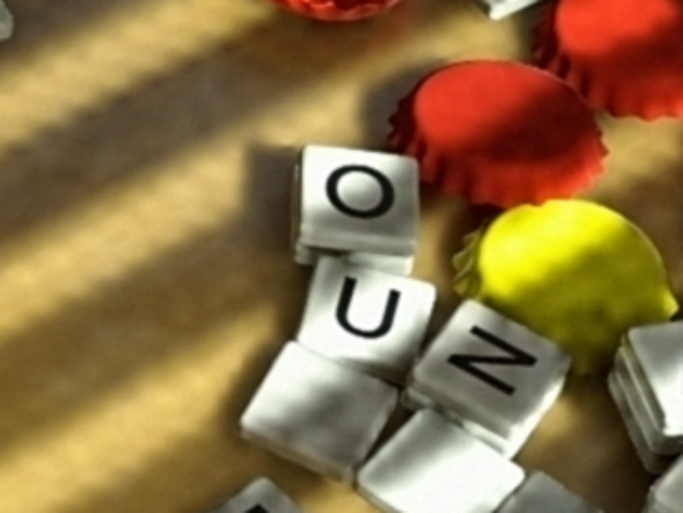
distance from camera to pixel (403,346):
52.7 centimeters.
line length pixel (520,124) to pixel (148,383):
7.7 centimeters.
estimated depth of pixel (148,383):
52.0 centimeters.
pixel (494,424) distance from viewpoint:
51.7 centimeters.
range to pixel (61,240):
53.6 centimeters.
